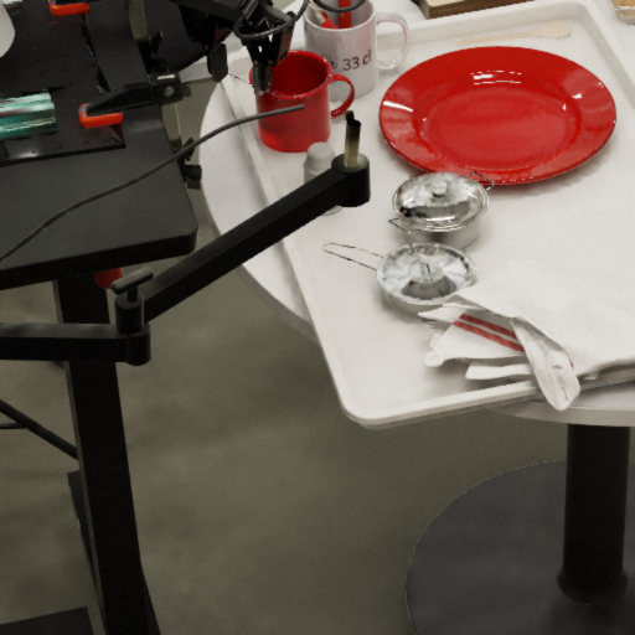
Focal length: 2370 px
I need to know which is nearer the camera, the point at column 600, row 623 or the white towel at pixel column 512, row 289. The white towel at pixel column 512, row 289
Calculate the distance from the wooden spoon at pixel column 561, row 29 to the red plate at pixel column 445, row 102. 20 centimeters
The steel pot at pixel column 459, row 238 to the white towel at pixel column 512, row 289, how far? 16 centimeters
